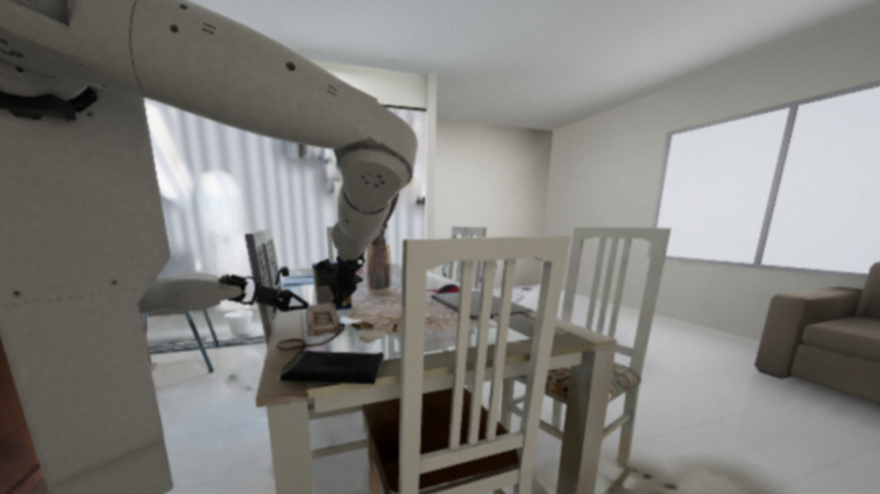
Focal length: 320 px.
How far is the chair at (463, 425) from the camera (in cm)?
99.5
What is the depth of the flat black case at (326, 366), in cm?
73.7
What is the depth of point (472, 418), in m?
0.799
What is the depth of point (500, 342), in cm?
75.9
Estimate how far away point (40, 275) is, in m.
0.469
